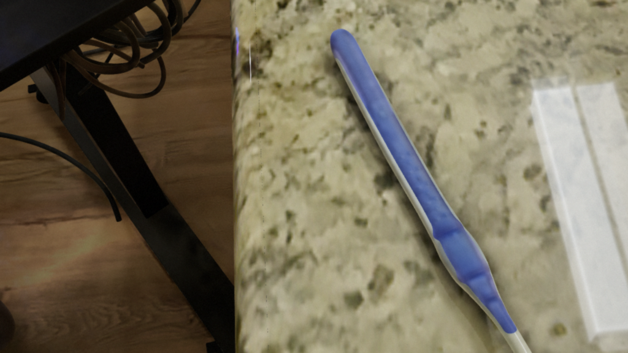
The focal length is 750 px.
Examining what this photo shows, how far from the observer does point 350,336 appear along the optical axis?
0.244 meters

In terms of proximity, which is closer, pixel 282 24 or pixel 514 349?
pixel 514 349

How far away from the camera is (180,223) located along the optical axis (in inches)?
45.04

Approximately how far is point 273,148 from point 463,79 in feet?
0.255

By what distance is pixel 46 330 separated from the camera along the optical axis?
115.0 cm

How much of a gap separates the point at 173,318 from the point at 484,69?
0.931 meters

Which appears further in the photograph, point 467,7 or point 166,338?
point 166,338

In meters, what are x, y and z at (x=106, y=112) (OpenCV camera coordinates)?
(-0.257, -0.079, 0.929)

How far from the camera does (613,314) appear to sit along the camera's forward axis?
0.785 feet

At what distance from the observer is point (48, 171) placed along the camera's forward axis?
1.293m

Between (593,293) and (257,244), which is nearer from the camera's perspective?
(593,293)

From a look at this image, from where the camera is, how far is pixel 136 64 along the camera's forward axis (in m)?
0.621

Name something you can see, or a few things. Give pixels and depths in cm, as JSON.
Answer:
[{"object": "blue toothbrush", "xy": [386, 124], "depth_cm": 27.2}]

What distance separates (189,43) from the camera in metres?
1.404

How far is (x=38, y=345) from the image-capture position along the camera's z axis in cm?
113.9

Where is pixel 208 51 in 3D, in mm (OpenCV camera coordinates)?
(-195, -232, 1390)

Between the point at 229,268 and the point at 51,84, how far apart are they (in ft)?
1.517

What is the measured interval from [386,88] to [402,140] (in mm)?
31
